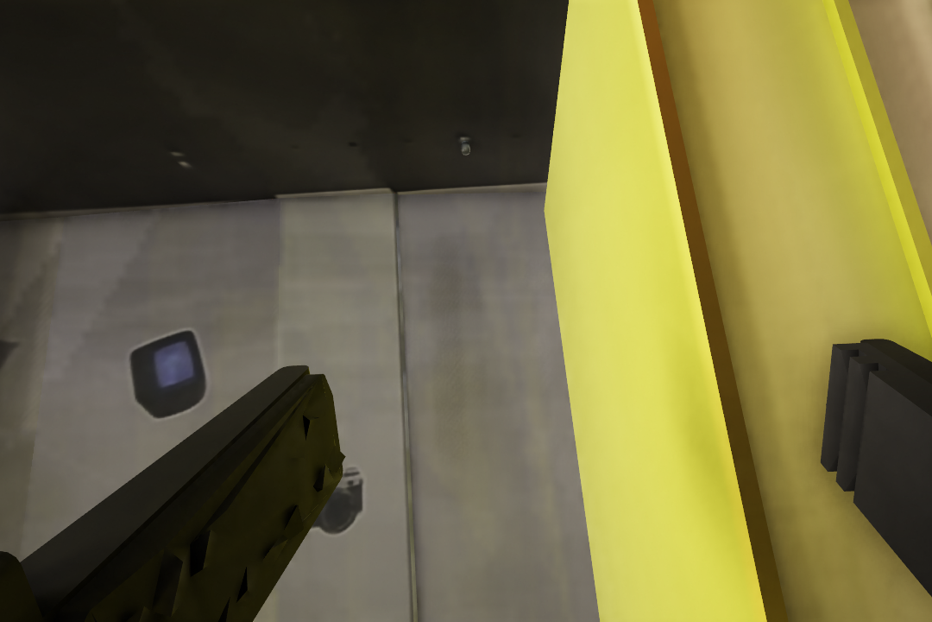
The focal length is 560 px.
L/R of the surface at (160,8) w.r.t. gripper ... left
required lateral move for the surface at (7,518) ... left
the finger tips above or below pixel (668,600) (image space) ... above
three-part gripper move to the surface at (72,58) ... 209 mm to the left / 66 mm up / 193 mm forward
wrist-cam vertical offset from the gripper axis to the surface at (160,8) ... 82 mm up
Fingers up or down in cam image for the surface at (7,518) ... down
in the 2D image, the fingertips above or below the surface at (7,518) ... above
